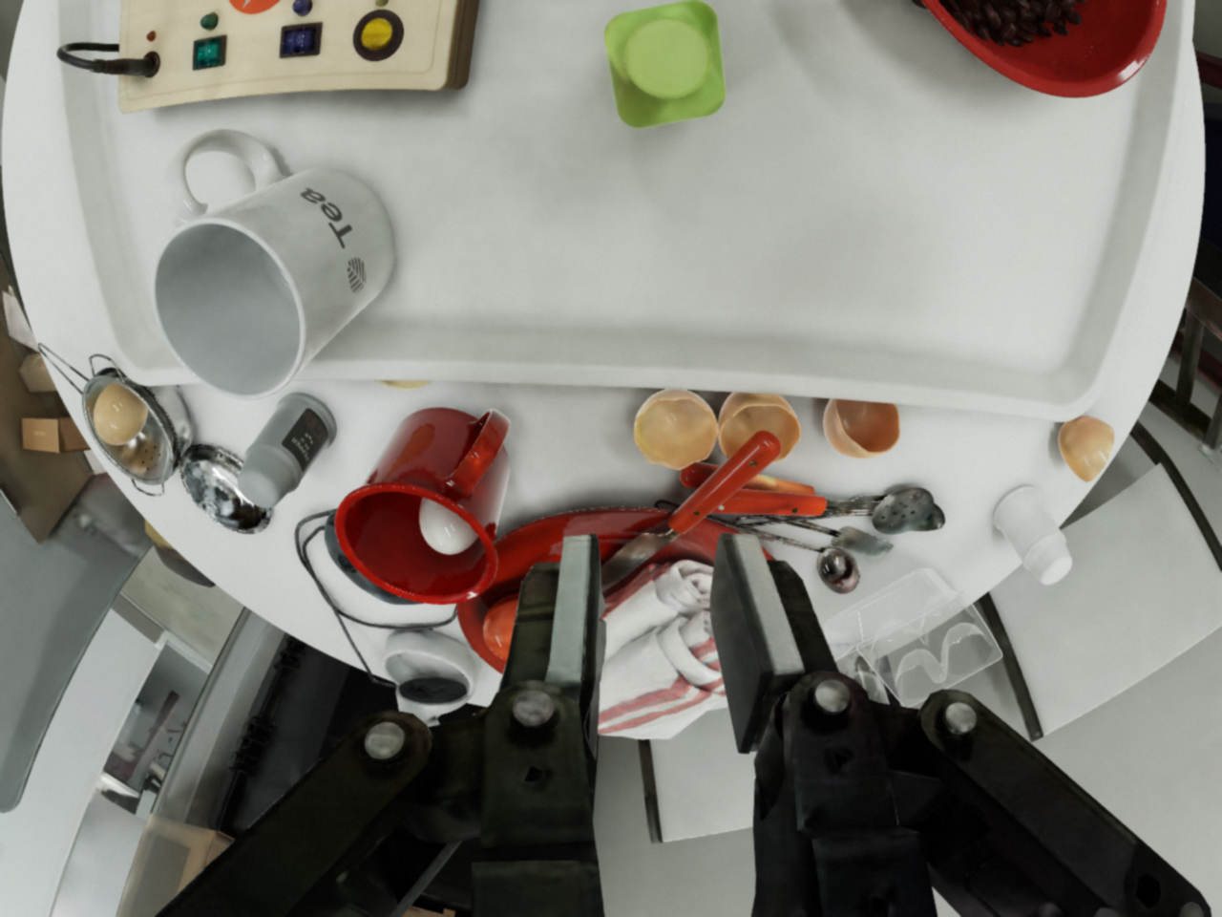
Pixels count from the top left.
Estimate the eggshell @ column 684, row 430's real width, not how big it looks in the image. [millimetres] about 45 millimetres
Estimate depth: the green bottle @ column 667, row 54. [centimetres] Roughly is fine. about 11 centimetres
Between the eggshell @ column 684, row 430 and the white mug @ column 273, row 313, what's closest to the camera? the white mug
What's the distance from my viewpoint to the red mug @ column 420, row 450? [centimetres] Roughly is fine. about 28 centimetres
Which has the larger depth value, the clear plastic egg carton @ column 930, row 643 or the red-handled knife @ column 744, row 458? the clear plastic egg carton
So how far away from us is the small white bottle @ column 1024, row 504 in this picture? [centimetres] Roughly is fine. about 33 centimetres
